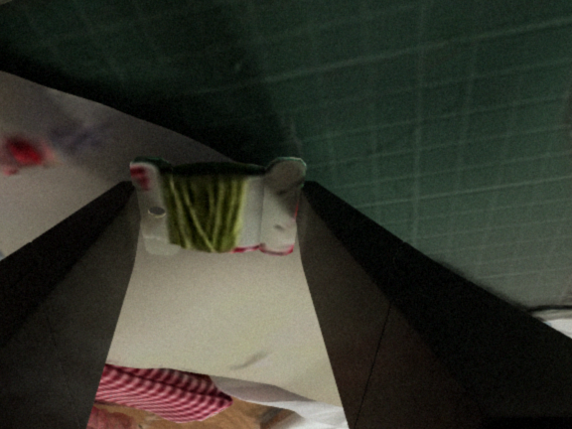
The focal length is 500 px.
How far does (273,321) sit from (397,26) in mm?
122

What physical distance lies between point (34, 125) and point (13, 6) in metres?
0.028

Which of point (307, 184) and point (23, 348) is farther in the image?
point (307, 184)

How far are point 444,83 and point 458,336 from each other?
6.1 cm

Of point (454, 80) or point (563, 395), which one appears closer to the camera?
point (563, 395)

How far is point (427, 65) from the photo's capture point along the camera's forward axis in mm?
104

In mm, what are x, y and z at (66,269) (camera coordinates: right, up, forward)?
(-34, -8, 75)

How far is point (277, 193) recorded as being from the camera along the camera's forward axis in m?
0.118

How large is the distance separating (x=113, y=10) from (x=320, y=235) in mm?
58

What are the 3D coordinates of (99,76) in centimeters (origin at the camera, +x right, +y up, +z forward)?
(-3.8, 2.8, 9.8)

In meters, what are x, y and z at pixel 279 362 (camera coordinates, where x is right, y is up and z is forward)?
(-0.004, -0.061, 0.223)

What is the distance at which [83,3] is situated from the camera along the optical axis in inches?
3.30

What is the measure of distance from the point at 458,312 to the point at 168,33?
6.7 centimetres

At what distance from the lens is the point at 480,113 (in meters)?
0.117

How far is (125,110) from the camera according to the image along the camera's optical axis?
0.106 m

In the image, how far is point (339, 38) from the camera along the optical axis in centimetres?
9.6

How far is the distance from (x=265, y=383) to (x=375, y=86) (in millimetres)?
178

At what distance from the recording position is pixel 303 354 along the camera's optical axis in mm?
216

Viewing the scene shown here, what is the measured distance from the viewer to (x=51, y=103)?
0.098 metres

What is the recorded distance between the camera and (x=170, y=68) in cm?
9.8
